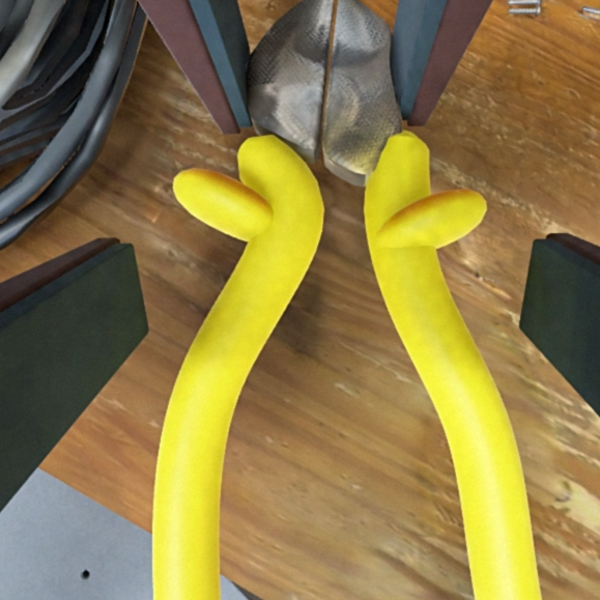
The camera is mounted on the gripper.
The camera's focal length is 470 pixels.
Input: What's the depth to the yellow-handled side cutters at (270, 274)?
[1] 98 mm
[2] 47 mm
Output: 1
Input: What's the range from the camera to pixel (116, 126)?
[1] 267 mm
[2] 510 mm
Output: 1
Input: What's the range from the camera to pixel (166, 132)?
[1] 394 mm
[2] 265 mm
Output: 2
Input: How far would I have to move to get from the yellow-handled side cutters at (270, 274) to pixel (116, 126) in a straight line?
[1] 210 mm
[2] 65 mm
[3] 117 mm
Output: 1
